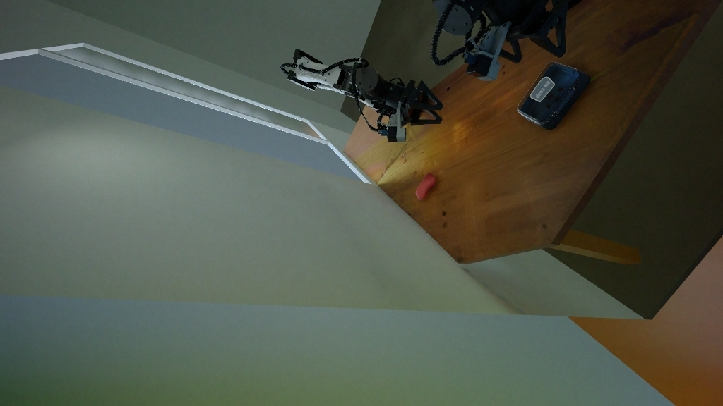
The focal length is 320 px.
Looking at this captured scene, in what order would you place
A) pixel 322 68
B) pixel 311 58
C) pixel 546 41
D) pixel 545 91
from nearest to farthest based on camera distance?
pixel 546 41 < pixel 545 91 < pixel 322 68 < pixel 311 58

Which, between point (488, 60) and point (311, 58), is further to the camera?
point (311, 58)

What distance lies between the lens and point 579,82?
647 mm

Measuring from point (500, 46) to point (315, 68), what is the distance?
536 mm

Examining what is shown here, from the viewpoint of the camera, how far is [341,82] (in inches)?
34.86

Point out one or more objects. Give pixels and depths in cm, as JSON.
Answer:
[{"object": "dark blue soap box", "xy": [554, 97], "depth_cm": 66.1}, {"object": "red soap bar", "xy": [422, 192], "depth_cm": 100.0}]

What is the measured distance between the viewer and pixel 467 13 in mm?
479

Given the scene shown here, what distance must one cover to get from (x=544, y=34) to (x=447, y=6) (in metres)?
0.170

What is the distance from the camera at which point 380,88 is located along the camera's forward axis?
785mm

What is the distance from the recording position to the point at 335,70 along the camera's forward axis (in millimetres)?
880

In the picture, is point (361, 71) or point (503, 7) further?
point (361, 71)

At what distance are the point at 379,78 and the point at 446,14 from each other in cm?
31.0

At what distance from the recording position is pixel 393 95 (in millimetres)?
813

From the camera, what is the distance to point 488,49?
0.556m

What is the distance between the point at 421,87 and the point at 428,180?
0.306 meters

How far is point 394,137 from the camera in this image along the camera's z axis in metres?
0.802

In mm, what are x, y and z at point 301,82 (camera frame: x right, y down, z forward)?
(-187, -376, 1004)

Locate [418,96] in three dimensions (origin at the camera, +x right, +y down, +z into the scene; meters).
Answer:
(0.135, -0.254, 0.768)
